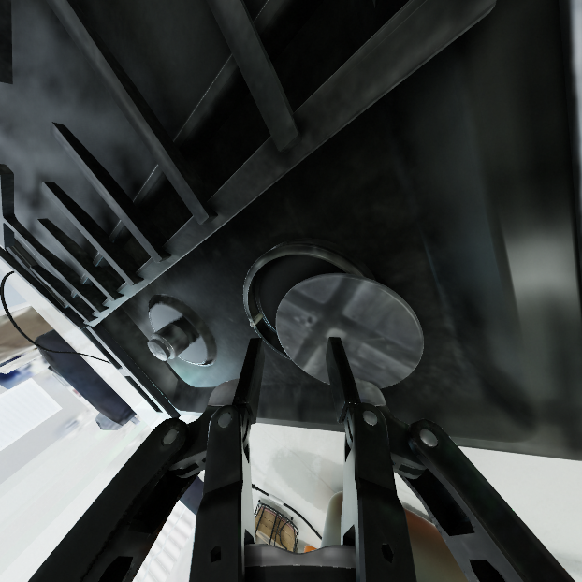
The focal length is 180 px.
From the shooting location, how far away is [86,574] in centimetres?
4.3

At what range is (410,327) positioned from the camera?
4.55 inches

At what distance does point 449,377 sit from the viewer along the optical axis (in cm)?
14.5

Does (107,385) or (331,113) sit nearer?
(331,113)

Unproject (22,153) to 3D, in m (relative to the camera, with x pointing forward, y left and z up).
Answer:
(0.150, 0.226, 0.116)

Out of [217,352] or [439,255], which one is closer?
[439,255]

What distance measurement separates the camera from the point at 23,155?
0.493 feet

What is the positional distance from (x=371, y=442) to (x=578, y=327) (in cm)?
11.2

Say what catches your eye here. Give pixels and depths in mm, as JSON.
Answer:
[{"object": "metal grate", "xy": [438, 9], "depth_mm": 47}]

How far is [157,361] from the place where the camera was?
1.122 feet

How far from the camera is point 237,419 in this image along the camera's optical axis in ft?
0.22

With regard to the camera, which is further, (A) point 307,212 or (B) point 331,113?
(A) point 307,212

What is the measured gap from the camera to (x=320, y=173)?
118mm

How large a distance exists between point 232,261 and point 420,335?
16.6 centimetres

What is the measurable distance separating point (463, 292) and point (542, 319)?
0.099ft

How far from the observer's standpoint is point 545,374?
0.10 meters

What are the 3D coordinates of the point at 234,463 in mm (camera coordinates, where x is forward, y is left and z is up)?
(58, 18, -55)

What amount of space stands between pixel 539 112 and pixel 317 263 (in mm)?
109
